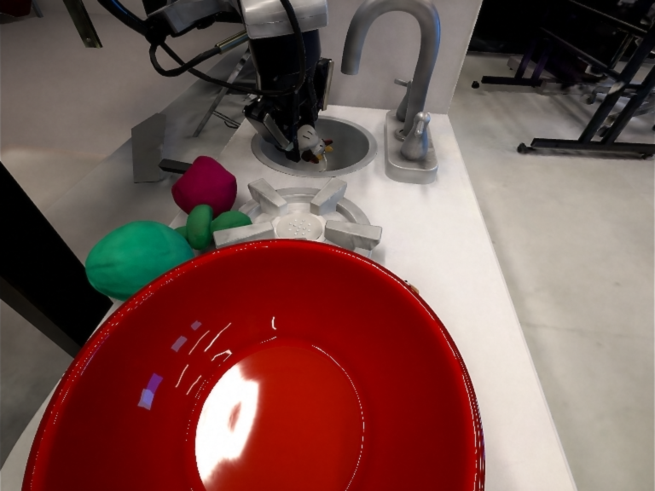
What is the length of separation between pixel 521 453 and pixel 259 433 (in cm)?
14.5

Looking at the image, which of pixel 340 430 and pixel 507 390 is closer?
pixel 340 430

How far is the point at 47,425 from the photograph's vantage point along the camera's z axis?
0.356 feet

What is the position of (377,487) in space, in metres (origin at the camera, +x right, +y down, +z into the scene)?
(0.021, 0.103, 0.134)

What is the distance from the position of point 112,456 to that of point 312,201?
0.22 metres

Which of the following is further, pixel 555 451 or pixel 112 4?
pixel 112 4

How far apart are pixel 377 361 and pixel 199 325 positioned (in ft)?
0.32

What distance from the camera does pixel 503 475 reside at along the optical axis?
16.9 centimetres

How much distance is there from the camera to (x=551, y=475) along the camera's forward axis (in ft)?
0.56

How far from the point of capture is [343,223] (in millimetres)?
267

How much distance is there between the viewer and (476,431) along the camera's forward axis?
0.11m

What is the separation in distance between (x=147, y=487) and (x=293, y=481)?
60 mm

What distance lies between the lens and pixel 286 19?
23.3 centimetres

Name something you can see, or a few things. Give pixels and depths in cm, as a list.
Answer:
- toy tap knob (409, 151): 34.7 cm
- toy tap spout (418, 8): 29.9 cm

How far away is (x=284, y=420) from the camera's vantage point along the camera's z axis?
15.9 centimetres

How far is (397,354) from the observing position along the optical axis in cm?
16.0

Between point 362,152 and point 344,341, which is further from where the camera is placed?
point 362,152

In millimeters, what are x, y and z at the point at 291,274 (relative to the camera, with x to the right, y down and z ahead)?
(-21, 17, 182)
